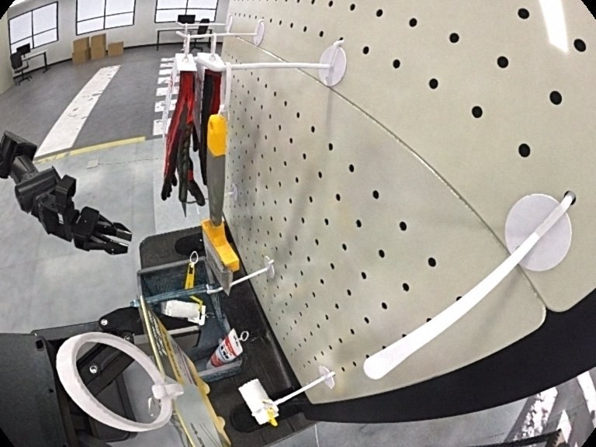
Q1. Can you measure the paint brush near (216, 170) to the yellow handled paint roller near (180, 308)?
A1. They're about 549 millimeters apart.

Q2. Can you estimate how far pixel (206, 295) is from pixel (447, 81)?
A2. Straight line: 759 millimeters.

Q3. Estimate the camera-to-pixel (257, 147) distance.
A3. Around 323 millimeters.

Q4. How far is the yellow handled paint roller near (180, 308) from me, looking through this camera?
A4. Around 588 millimeters.

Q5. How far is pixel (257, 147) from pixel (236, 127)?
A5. It's about 102 millimeters.

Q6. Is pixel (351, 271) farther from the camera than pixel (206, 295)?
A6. no

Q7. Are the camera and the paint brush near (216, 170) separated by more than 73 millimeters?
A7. yes

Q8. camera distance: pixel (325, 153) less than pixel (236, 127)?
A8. yes

